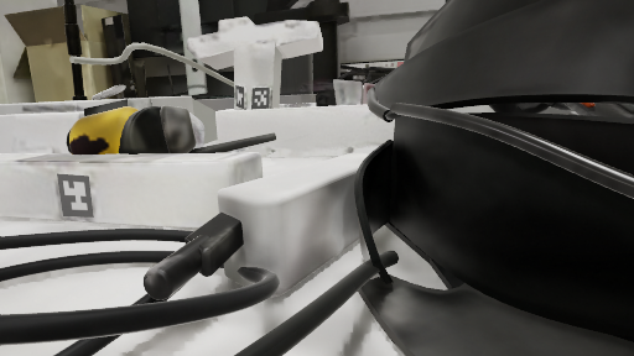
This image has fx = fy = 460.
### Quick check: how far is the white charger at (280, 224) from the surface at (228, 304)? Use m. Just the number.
0.040

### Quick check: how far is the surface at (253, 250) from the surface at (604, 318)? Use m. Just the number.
0.080

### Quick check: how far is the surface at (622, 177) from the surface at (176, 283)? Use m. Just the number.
0.084

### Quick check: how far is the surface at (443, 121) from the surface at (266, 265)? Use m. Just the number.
0.058

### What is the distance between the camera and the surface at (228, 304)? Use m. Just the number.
0.083

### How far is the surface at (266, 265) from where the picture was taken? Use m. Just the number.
0.121

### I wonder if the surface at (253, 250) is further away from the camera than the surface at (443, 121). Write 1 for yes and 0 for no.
1

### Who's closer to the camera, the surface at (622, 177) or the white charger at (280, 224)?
surface at (622, 177)

